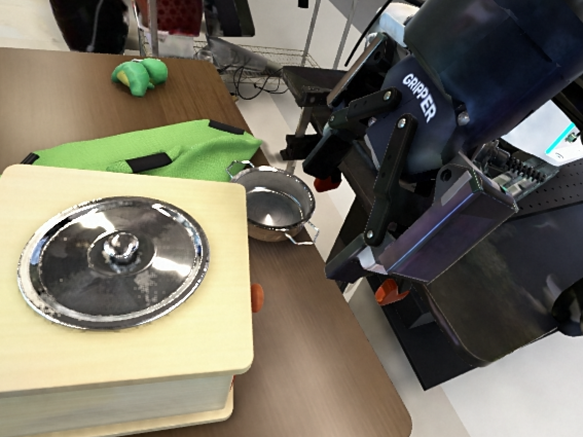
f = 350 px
Along its longest axis, the green plush toy at (132, 73) measures 6.2 centimeters.
From the viewpoint of this photo, the silver pot at (285, 209) is 43.2 centimeters away.
The distance from the camera to the green plush toy at (132, 73) is 47.5 centimeters.
